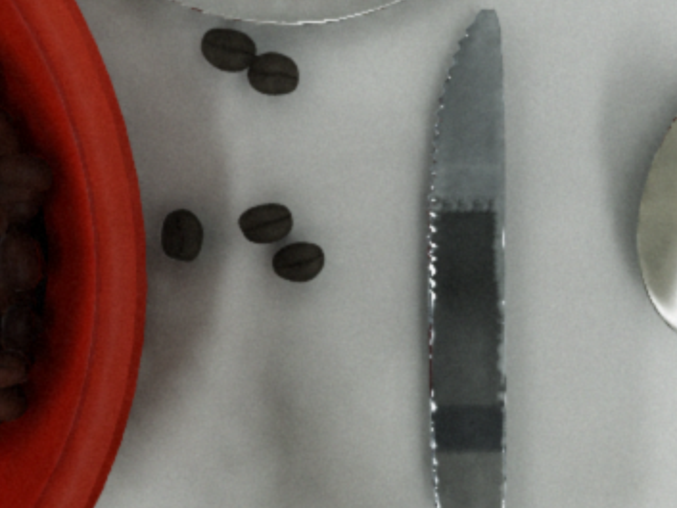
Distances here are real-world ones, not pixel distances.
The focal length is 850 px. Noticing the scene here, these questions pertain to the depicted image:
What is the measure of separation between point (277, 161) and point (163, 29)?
0.035 metres

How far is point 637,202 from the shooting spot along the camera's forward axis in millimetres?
177

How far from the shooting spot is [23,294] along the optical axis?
0.565ft

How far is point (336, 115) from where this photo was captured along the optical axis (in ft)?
0.596

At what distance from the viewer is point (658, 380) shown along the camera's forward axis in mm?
178

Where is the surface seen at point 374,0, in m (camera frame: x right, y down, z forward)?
(0.007, -0.044, 0.153)

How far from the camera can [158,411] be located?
0.187 m

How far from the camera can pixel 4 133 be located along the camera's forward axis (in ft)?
0.550

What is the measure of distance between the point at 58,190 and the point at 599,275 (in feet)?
0.369

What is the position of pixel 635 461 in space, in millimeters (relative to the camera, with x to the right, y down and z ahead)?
(66, 46, 179)

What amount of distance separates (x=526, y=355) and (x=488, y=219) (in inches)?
1.23

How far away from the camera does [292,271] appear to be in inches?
7.00

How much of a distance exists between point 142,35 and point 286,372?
76 millimetres

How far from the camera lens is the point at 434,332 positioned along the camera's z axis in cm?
17.7

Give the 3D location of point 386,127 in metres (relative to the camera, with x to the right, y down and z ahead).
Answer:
(0.011, -0.026, 0.181)

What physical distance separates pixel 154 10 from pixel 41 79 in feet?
0.113

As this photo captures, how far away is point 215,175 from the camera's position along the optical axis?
0.603 feet
